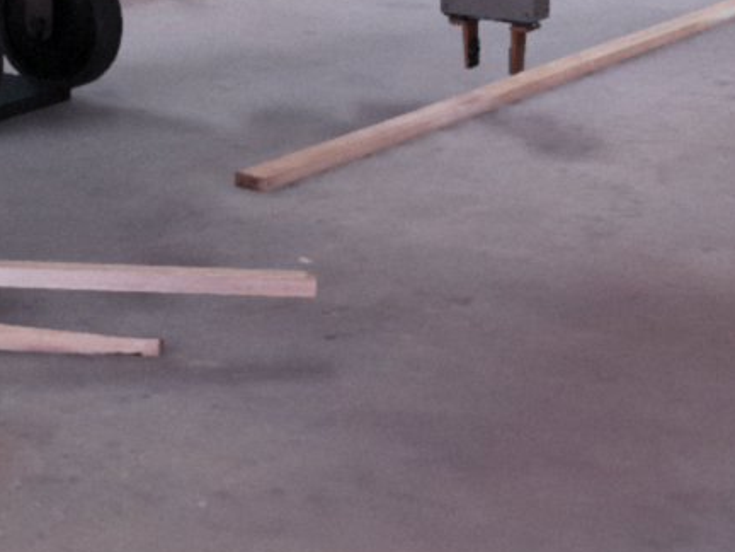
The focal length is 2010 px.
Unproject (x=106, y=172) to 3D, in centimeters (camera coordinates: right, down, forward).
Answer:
(-30.8, -12.1, 237.0)

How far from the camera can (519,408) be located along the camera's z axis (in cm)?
172.2

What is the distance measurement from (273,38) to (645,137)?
0.750 m

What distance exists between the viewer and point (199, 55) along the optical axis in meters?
3.001

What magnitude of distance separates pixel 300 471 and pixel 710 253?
731 millimetres

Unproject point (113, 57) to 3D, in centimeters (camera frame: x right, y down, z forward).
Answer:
(-33.6, -28.9, 265.7)

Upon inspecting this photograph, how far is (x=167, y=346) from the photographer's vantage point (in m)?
1.833

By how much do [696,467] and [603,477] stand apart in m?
0.082

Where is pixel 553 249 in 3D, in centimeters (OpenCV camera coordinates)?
(19.8, -2.8, 214.7)

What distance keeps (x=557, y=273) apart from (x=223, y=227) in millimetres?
372

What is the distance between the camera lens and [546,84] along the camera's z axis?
112.36 inches

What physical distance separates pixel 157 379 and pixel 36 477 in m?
0.224

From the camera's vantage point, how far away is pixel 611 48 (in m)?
3.040

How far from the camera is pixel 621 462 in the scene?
1.620 meters

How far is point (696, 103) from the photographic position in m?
2.804

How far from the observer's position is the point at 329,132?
101.76 inches

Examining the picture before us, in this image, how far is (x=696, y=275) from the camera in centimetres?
208.1

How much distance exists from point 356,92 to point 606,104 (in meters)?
0.346
